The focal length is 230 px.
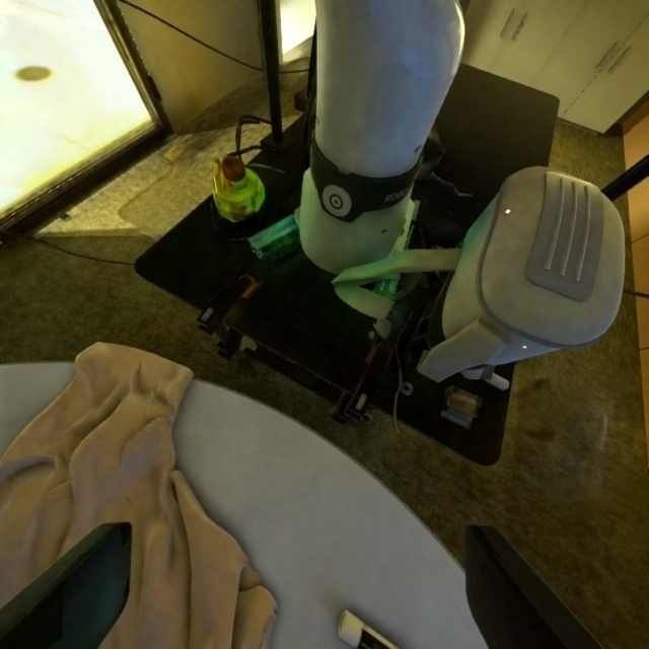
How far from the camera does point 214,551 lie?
0.236 m

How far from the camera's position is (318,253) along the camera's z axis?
32.5 cm

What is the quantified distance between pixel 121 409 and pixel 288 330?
0.742ft

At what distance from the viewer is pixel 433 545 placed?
27.6cm

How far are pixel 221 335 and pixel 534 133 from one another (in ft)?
3.184

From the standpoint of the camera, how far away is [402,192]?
0.240 metres

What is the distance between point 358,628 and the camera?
0.232 metres

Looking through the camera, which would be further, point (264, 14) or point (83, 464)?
point (264, 14)

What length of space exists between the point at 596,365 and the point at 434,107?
1741 millimetres

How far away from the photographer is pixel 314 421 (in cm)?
98.3

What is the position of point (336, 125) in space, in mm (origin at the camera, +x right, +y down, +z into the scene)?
(10, -168, 193)

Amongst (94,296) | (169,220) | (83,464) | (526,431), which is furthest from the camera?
(169,220)

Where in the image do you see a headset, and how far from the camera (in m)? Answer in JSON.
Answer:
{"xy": [498, 312], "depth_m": 0.152}

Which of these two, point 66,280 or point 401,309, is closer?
point 401,309

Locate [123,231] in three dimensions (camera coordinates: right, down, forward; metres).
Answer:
(-1.122, -0.517, 1.276)

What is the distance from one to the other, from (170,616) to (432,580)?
0.907 ft

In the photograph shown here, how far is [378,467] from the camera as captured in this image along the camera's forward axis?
3.071 ft

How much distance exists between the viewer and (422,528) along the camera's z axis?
281mm
